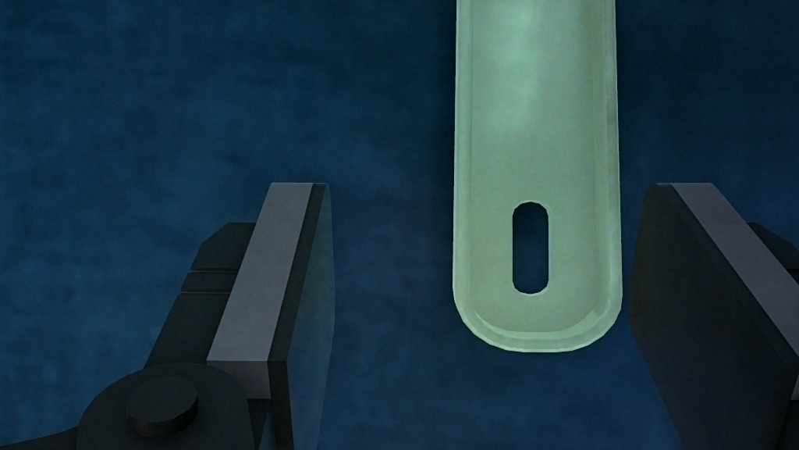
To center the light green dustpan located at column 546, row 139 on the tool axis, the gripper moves 1.1 centimeters right and 0.6 centimeters up.
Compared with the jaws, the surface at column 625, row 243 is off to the right.
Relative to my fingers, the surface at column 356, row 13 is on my left.
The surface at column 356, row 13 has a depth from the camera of 14.2 centimeters.
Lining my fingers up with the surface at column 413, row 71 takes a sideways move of 0.9 centimeters left.
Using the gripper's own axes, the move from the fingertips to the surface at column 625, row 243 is 2.9 centimeters right, 1.9 centimeters down and 3.9 centimeters forward.
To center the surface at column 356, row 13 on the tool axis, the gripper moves 1.9 centimeters left and 1.7 centimeters up.
